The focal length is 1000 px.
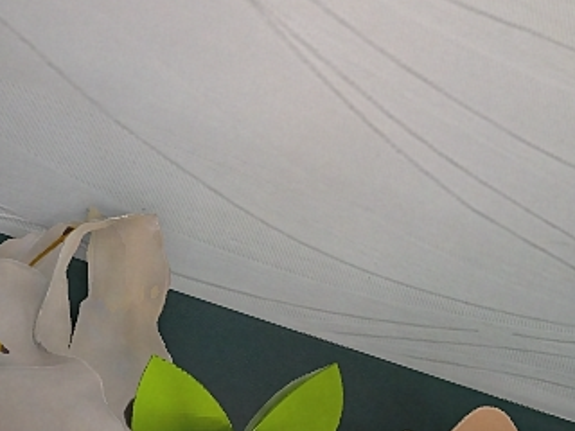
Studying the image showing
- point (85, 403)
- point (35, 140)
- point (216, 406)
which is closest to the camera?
point (216, 406)

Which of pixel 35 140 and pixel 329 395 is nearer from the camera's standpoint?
pixel 329 395

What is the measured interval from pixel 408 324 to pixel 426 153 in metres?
0.158

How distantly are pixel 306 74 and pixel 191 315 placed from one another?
0.183m

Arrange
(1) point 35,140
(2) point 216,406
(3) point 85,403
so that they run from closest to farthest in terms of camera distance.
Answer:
(2) point 216,406 → (3) point 85,403 → (1) point 35,140

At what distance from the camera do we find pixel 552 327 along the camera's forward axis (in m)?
0.775

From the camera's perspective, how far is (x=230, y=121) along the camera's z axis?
63.1 cm

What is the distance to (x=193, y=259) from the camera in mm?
699

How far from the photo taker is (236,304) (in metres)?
0.730

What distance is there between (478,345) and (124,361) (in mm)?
306

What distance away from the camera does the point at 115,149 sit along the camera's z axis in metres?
0.635

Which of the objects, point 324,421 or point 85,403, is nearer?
point 324,421

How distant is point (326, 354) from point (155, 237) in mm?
158

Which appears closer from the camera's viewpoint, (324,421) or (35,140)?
(324,421)

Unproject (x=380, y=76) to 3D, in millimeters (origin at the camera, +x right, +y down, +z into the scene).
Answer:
(58, -87, 621)

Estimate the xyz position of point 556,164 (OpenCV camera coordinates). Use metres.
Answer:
(0.183, -0.035, 0.676)

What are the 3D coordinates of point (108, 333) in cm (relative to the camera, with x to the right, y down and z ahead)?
(-10.9, 7.2, 61.3)

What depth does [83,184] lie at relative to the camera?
25.56 inches

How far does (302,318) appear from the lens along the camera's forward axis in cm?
74.5

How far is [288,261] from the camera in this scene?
2.327 ft

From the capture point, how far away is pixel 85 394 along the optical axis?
459 mm

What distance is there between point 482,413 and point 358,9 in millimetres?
267

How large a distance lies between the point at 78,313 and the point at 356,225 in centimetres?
20.0
